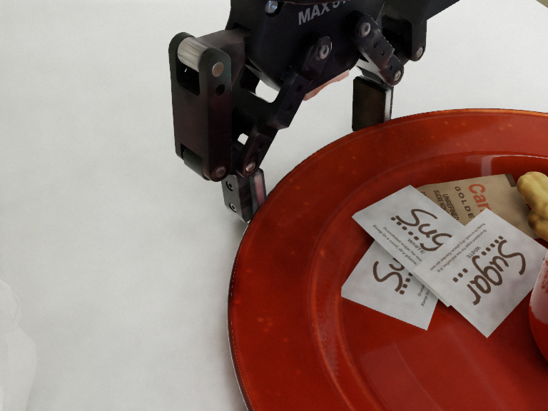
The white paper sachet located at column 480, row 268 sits 0.278 m from the camera.
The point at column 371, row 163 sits 0.319 m from the camera.
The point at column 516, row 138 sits 0.330 m from the camera.
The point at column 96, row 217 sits 0.321 m from the camera.
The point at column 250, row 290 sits 0.258 m from the camera.
